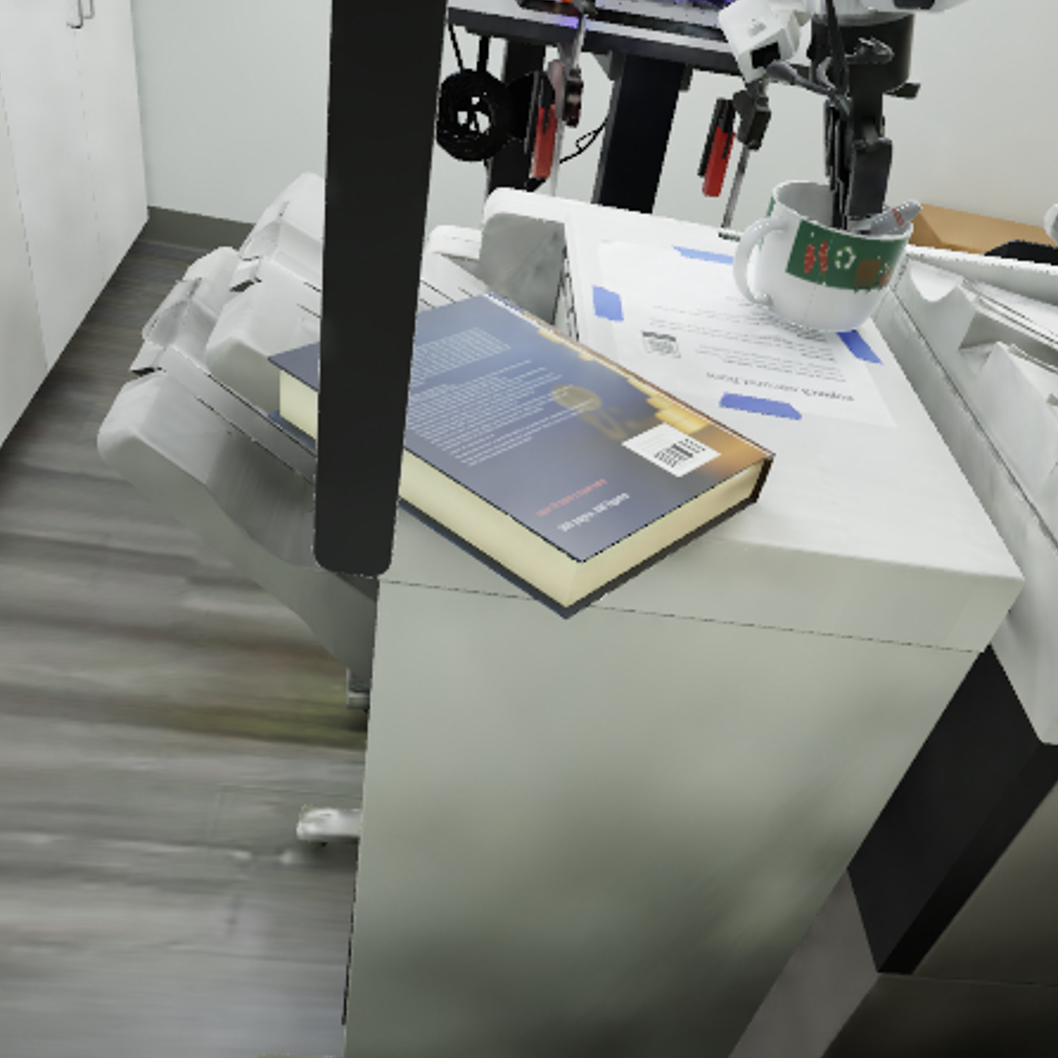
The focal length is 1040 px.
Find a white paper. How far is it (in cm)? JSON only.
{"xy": [795, 368], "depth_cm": 82.9}
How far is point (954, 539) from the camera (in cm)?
68.2
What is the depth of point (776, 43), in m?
0.715
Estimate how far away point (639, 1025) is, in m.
1.040
